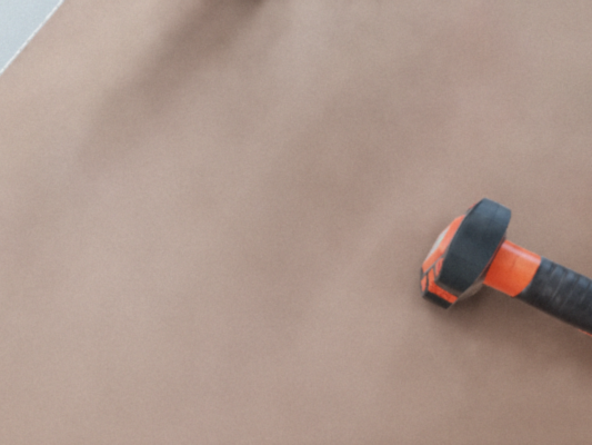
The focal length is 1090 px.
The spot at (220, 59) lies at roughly 0.964 m from the camera.
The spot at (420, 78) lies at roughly 0.896 m from the camera.
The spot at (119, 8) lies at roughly 1.024 m from the camera.
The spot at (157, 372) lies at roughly 0.862 m from the camera.
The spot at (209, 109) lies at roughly 0.946 m from the camera.
